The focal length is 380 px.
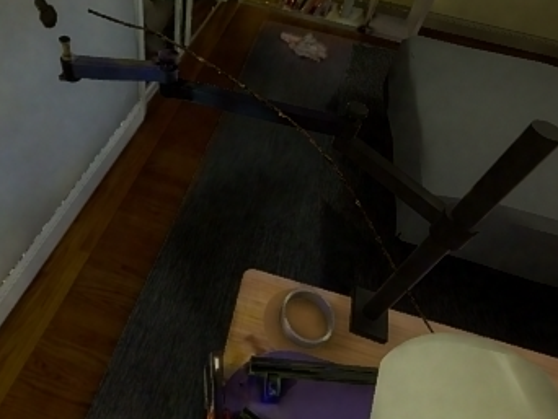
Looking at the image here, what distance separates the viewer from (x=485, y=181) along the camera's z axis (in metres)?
0.429

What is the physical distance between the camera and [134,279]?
1422 millimetres

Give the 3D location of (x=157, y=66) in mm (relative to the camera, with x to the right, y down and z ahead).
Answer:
(-164, -192, 471)

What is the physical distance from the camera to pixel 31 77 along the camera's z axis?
0.954 meters

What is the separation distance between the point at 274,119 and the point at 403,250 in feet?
4.467

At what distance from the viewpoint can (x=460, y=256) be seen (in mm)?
1473

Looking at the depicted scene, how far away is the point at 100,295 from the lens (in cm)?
135.9

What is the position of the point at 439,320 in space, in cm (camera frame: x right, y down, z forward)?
(58.4, 39.3, 162.7)

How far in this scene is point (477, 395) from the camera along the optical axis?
0.724 feet

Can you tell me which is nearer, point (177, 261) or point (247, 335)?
point (247, 335)

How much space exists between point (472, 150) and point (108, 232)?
1.390 metres

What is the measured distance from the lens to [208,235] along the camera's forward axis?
159.5 cm

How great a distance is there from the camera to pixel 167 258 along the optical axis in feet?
4.904

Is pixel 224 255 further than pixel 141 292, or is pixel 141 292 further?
pixel 224 255

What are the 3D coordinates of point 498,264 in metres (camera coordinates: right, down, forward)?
(0.730, 0.167, 1.466)

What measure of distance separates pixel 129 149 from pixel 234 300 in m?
0.885

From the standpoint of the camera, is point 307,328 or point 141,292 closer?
point 307,328

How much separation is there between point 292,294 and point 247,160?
128.9 cm

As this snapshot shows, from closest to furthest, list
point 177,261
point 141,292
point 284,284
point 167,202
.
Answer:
point 284,284 < point 141,292 < point 177,261 < point 167,202

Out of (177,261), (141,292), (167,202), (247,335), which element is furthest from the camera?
(167,202)

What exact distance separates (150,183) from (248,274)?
113.8cm

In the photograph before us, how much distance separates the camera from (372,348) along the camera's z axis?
68.5 centimetres

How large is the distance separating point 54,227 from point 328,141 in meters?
1.404
